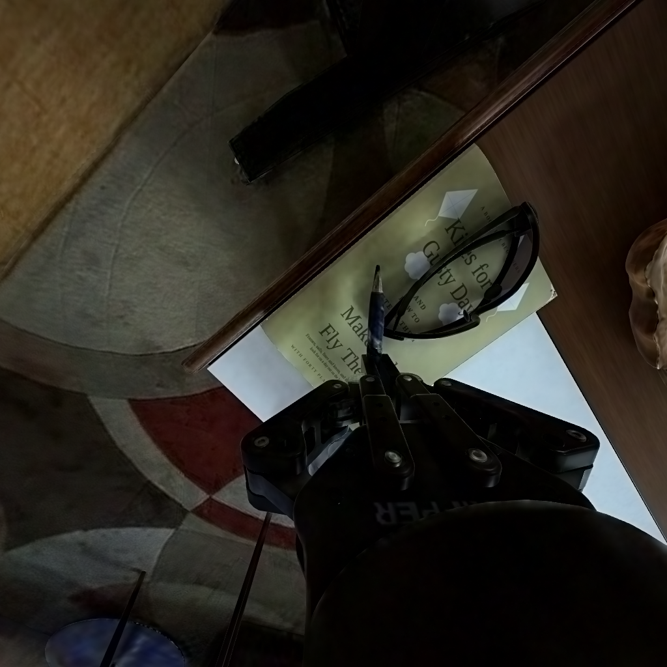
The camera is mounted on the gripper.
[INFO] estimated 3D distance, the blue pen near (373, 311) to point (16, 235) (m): 0.94
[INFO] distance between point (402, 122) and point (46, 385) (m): 1.17
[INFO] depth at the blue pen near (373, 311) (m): 0.15
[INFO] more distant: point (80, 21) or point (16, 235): point (16, 235)
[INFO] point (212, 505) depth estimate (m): 0.80
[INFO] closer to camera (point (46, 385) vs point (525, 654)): point (525, 654)
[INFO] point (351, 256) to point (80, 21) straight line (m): 0.84
